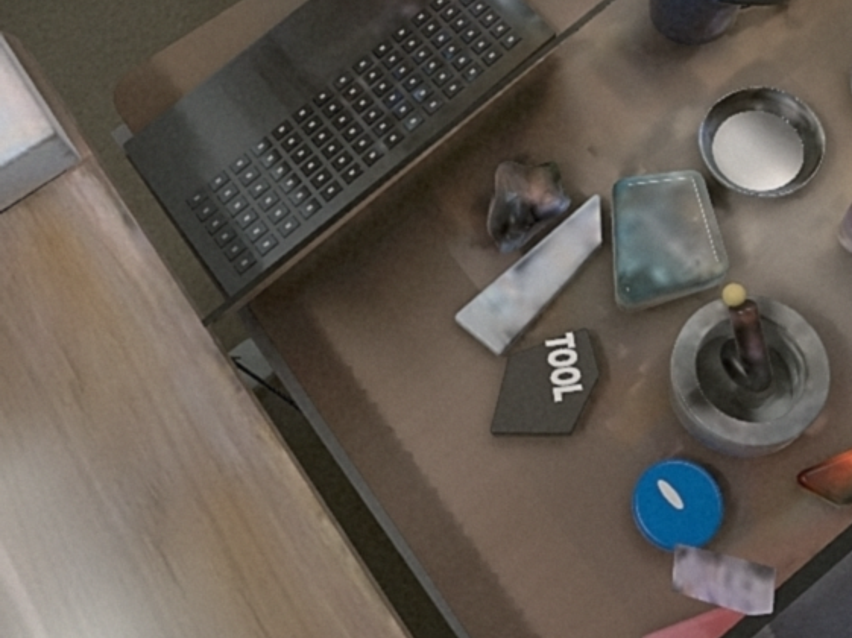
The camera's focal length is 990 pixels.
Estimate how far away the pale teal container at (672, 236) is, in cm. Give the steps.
Physical span ≈ 9.7 cm
Edge pixels: (640, 176), (677, 297)
Span in the image = √((677 - 640)² + (297 - 176)²) = 127 px
Depth = focal length × physical span / span in the image = 990 × 9.7 / 127 = 75.6 cm
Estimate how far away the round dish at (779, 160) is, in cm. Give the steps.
Physical span ≈ 9.9 cm
Edge pixels: (698, 142), (825, 142)
Span in the image = 825 - 698 = 127 px
Depth = focal length × physical span / span in the image = 990 × 9.9 / 127 = 77.2 cm
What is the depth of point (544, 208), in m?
0.77
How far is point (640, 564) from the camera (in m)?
0.69
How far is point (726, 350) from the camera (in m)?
0.70
